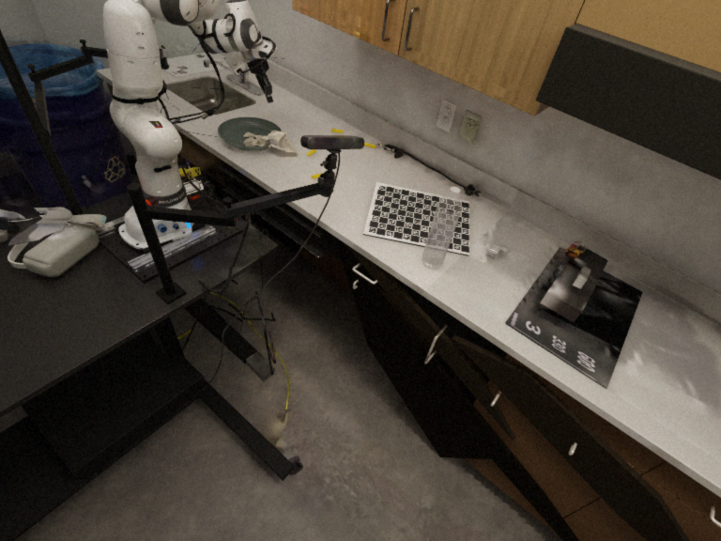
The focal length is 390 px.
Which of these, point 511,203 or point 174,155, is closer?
point 174,155

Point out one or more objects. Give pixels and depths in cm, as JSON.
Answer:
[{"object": "rounded rectangular case", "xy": [67, 253], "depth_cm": 122.4}, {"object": "beige towel", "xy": [282, 145], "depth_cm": 163.3}, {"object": "water bottle", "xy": [447, 224], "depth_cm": 113.2}]

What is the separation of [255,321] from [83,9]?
183.3cm

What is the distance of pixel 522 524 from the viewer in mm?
1541

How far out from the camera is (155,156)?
1.106 m

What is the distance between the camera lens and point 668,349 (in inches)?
44.65

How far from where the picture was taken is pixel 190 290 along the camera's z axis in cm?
124.3

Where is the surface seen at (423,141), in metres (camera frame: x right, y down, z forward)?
(0.280, -0.554, 1.676)

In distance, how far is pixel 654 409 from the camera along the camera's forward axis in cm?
98.6

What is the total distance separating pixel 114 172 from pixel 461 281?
81.07 inches

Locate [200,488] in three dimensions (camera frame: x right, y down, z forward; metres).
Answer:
(-0.594, 0.826, 1.563)

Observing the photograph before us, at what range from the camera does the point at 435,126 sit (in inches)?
63.69

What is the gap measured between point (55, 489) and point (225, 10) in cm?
221.4

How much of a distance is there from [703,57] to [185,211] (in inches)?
46.47

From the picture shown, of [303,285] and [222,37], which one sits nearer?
[222,37]

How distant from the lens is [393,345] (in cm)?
148.9

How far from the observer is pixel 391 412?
182.9cm

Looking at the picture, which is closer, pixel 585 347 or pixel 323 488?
pixel 585 347
